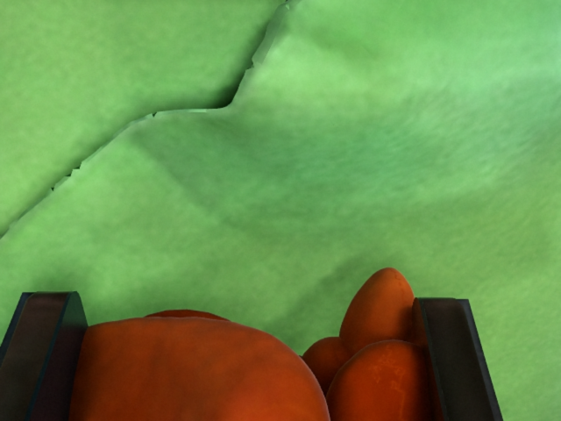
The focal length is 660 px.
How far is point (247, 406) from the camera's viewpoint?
67mm

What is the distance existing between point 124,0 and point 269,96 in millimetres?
30

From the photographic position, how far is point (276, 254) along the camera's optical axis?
12.4 cm

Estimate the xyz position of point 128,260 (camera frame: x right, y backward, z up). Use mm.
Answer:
(-27, -119, -9)

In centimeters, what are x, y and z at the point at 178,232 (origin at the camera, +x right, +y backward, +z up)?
(-1.8, -11.9, -0.4)

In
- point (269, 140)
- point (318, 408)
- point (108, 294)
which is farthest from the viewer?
point (108, 294)

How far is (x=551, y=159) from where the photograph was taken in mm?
116

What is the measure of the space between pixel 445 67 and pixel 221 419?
0.058 metres

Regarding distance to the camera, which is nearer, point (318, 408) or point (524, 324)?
point (318, 408)

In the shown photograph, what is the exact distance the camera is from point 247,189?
11.3cm

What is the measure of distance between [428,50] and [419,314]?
1.46 inches

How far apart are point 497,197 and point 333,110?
0.043 m

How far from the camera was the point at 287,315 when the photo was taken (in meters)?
0.131

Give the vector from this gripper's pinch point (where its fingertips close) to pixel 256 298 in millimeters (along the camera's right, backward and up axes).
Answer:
(0, -24, 0)

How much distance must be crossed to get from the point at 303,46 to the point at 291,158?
0.019 metres

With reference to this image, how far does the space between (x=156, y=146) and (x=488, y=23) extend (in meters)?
0.055

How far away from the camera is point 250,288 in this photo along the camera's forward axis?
0.127 metres

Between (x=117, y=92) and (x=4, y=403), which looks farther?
(x=117, y=92)

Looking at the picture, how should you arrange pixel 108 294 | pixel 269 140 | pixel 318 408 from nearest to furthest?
pixel 318 408, pixel 269 140, pixel 108 294

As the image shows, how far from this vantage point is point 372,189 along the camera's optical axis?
0.113m

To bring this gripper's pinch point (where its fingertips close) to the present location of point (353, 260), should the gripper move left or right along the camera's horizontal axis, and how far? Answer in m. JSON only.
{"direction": "right", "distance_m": 0.019}

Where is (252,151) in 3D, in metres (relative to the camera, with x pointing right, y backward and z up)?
(-0.004, -0.103, 0.009)

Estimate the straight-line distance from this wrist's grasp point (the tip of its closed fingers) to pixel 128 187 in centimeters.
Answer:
3.1

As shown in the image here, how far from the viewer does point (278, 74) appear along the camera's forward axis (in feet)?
0.295

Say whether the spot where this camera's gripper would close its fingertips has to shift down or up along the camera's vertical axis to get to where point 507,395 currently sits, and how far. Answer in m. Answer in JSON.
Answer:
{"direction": "down", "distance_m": 0.025}

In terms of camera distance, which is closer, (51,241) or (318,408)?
(318,408)

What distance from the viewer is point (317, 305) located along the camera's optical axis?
0.131m
